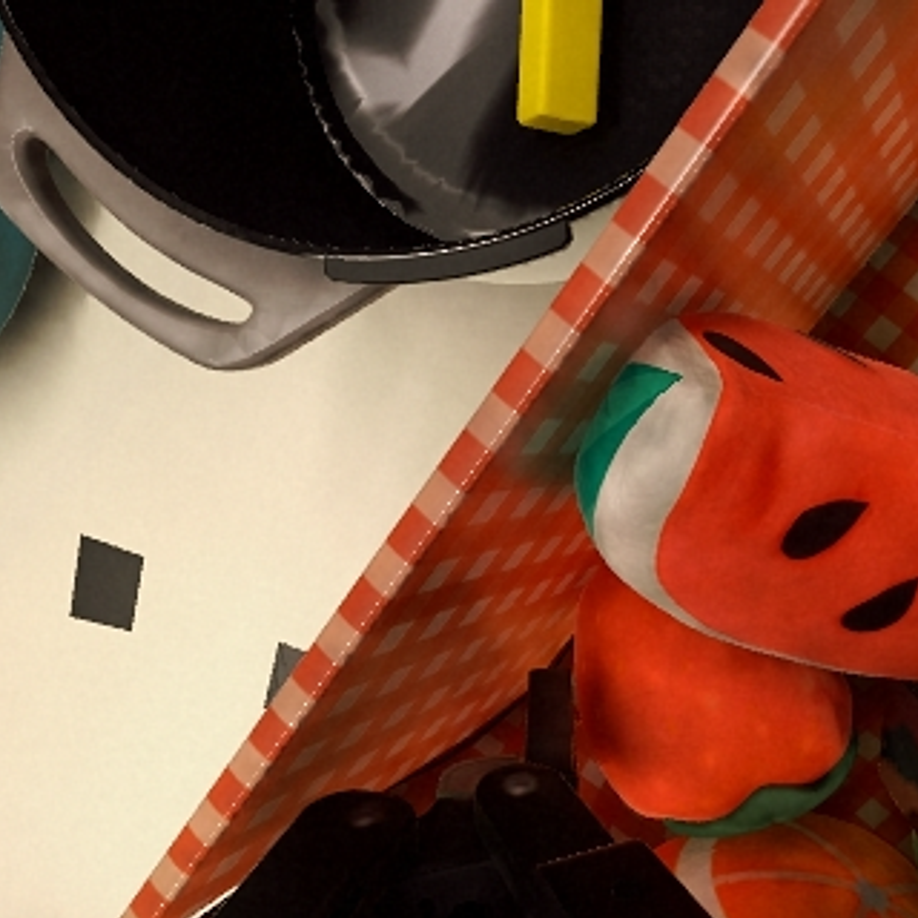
- What is the lateral distance, with direction, from the gripper tips to the yellow block, in centimetres? Tell me briefly.
- 2.5 centimeters to the left, more or less.
- Okay so which is closer to the fingers, point x=150, y=804 or point x=291, y=167? Tell me briefly.
- Point x=291, y=167 is the closer one.
- Moving forward 6.4 centimeters along where it's aimed, does the hand stay short of the yellow block?
- Nope
